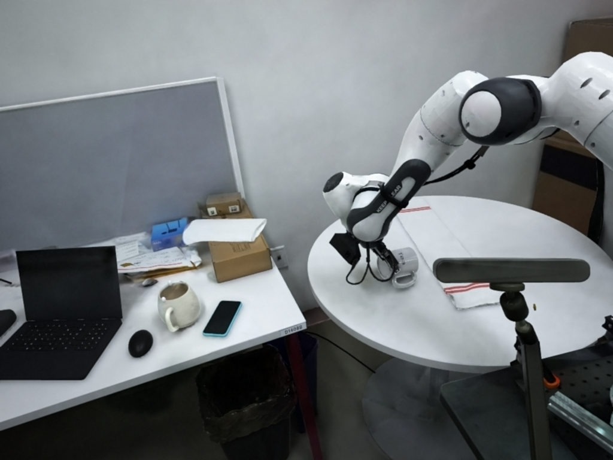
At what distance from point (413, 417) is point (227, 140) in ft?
4.275

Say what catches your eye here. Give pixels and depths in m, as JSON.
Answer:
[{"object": "envelope", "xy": [173, 262], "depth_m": 1.383}, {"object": "white mug", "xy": [409, 261], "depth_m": 1.185}, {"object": "cream mug", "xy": [174, 308], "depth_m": 1.083}, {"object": "white sleeve", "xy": [231, 233], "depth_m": 1.388}, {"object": "laptop", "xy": [51, 353], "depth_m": 1.074}, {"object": "bin", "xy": [227, 391], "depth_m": 1.534}]

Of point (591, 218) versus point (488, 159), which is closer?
point (591, 218)

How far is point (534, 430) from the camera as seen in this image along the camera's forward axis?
50.7 cm

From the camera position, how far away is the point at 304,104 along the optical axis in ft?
5.428

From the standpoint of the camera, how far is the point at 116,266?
3.797 ft

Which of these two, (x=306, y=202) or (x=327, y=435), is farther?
(x=306, y=202)

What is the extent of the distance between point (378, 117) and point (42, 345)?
1.475 metres

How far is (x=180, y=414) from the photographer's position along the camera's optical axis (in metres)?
1.763

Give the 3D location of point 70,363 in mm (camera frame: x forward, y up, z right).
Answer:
(1037, -338, -600)

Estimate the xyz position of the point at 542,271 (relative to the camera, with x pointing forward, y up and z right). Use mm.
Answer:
(486, -50, 281)

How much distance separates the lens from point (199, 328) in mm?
1124

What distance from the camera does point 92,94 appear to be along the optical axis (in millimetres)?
1364

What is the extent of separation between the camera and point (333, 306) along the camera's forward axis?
1.145 meters

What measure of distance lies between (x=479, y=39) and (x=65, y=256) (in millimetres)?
1823

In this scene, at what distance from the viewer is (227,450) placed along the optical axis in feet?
4.528

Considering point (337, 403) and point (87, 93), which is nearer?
point (87, 93)

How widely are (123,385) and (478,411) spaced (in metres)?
0.795
